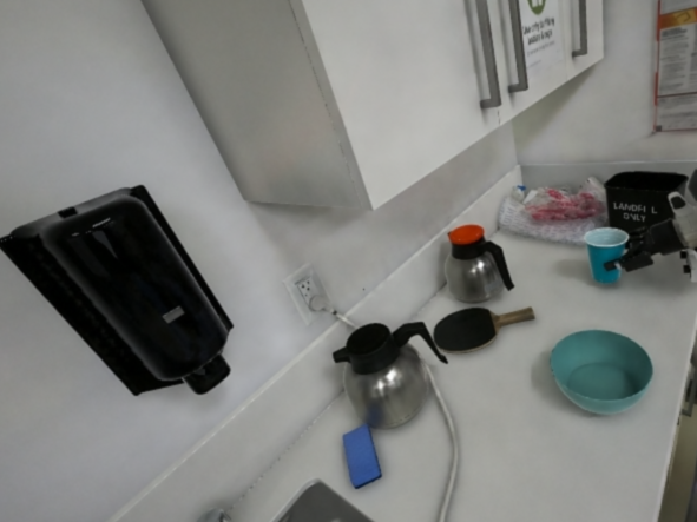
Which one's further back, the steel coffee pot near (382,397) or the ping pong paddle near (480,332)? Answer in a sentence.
The ping pong paddle is further away.

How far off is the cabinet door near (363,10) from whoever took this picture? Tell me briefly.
Approximately 419 mm.

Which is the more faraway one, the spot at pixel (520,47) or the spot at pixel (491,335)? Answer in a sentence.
The spot at pixel (491,335) is deeper.

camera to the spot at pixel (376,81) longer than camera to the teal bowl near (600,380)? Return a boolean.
false

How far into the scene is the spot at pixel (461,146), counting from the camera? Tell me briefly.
Approximately 565 mm.

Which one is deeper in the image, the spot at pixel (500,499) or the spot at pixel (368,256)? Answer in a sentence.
The spot at pixel (368,256) is further away.

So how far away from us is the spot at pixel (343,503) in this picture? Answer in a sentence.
It's about 722 mm away.

